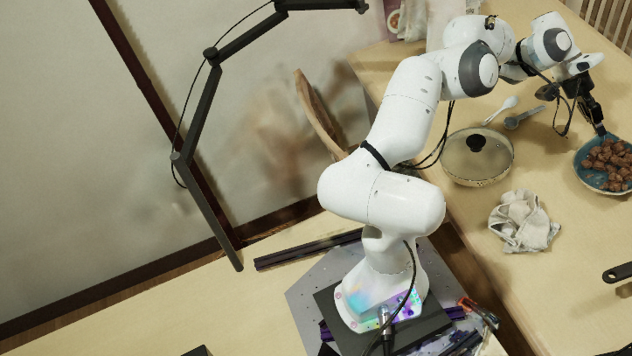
> Who's farther from the camera here, the surface at (290, 57) or the glass lid seen at (488, 146)?
The surface at (290, 57)
> I need the actual distance from the glass lid seen at (488, 146) to the dark brown pole seen at (96, 3), not the on-screen one.
4 ft
> What's the z-distance of the dark brown pole seen at (96, 3) from the camera?
5 ft
> I'm wondering how far the surface at (195, 88) is from the surface at (335, 92).
2 ft
> Distance of the surface at (167, 251) from camera < 10 ft?
Yes
> I need to know: is the surface at (335, 92) over 17 ft from the camera?
No
